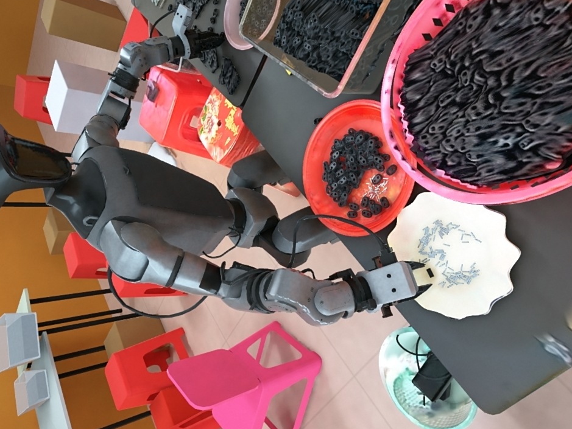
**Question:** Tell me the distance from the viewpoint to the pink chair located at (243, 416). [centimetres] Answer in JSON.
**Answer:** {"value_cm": 167.1}

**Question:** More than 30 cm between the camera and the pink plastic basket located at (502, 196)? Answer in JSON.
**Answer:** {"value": true}

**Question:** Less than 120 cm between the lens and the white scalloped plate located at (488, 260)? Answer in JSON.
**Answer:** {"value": true}

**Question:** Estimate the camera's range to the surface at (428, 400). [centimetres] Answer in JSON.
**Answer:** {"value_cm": 109.7}

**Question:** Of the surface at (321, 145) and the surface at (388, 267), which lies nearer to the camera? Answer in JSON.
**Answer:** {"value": "surface at (388, 267)"}

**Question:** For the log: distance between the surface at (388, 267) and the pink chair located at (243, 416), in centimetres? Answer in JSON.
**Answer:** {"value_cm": 138.1}

